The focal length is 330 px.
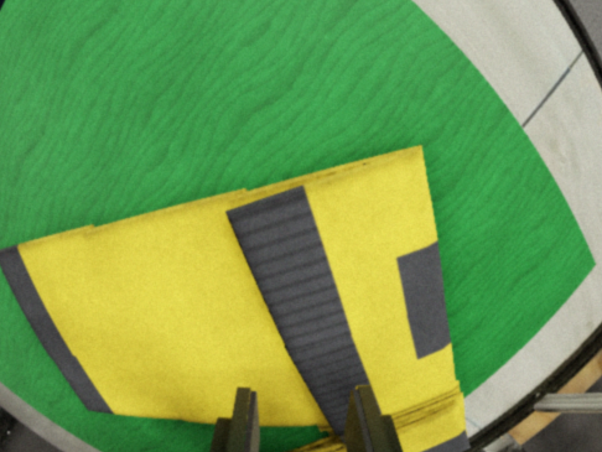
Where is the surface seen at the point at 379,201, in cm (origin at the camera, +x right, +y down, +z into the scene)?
(3.1, -1.0, 12.9)

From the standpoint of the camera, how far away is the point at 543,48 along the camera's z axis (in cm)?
17.9

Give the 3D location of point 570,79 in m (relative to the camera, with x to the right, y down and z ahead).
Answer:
(0.215, -0.114, 0.187)

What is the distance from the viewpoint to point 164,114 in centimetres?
12.1

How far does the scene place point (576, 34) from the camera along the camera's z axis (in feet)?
0.569

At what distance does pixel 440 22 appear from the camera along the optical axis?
17.5 cm

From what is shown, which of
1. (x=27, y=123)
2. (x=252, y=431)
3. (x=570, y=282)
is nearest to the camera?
(x=252, y=431)

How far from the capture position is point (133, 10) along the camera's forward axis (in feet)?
0.340

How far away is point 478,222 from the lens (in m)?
0.144

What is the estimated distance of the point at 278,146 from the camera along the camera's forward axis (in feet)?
0.421

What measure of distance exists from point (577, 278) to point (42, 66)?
31.8cm

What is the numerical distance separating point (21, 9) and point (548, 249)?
0.300m

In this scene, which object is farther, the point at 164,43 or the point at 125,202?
the point at 125,202

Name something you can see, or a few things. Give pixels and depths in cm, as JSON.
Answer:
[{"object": "shorts", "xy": [289, 291], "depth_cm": 14.1}]

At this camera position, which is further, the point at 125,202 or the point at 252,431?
the point at 125,202

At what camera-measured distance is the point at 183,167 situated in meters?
0.129

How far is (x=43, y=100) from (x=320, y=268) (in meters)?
0.147

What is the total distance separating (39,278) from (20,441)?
0.526 metres
